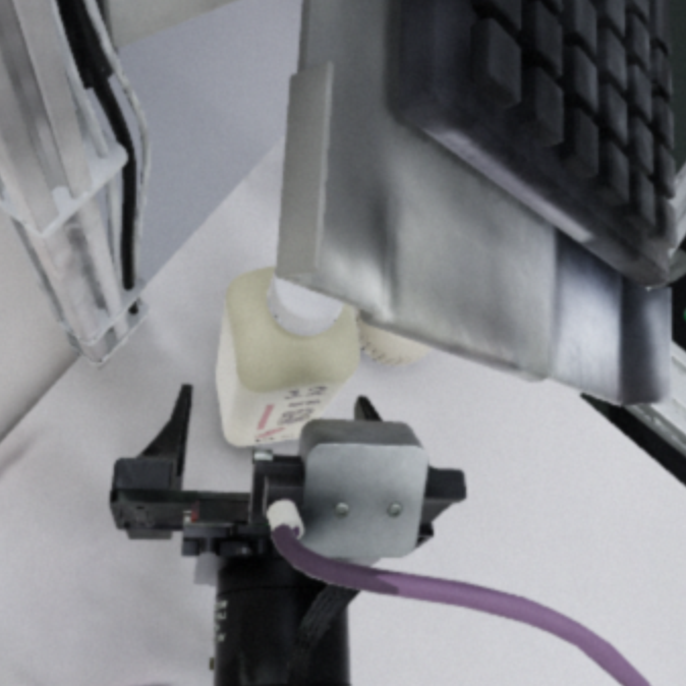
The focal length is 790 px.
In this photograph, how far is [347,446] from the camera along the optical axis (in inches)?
10.11

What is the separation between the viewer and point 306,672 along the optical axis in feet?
0.891

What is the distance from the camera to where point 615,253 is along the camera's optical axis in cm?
25.9

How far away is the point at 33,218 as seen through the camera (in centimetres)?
30.4

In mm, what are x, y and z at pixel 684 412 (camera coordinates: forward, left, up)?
(620, -275, -56)

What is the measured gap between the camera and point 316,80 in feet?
0.533

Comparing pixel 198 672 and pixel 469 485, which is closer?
pixel 198 672

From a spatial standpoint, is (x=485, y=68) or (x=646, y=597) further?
(x=646, y=597)

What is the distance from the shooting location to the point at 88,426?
50.5 centimetres

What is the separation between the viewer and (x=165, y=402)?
1.699ft

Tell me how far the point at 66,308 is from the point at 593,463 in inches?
14.52

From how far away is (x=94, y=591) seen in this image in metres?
0.478

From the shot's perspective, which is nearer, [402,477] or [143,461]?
[402,477]

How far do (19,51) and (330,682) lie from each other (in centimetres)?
24.5

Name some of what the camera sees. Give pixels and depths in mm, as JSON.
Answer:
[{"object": "computer keyboard", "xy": [493, 3], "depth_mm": 186}]

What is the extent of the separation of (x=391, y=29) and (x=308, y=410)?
25.9 centimetres

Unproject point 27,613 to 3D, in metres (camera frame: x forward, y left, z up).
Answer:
(0.468, 0.184, -0.159)

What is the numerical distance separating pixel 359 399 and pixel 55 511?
0.206m
